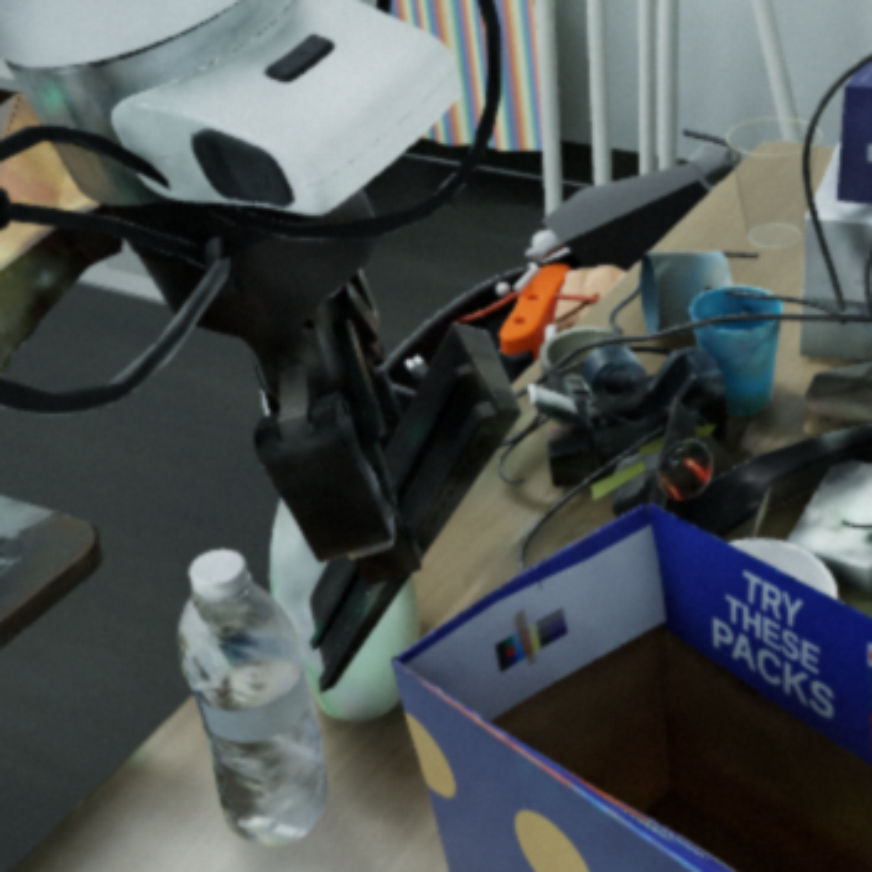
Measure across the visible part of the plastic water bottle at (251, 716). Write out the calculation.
True size ≈ 6.4 cm
Opposite edges: (203, 729), (314, 700)
Size in pixels = √((314 - 203)² + (729 - 700)²) = 115 px
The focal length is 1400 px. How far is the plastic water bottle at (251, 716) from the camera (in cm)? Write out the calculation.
Distance = focal length × true size / size in pixels = 1400 × 6.4 / 115 = 77.9 cm
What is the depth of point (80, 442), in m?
2.323
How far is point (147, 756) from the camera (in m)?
0.917
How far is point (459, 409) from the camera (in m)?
0.518
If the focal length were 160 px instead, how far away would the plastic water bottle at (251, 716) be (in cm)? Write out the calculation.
Distance = focal length × true size / size in pixels = 160 × 6.4 / 115 = 8.9 cm
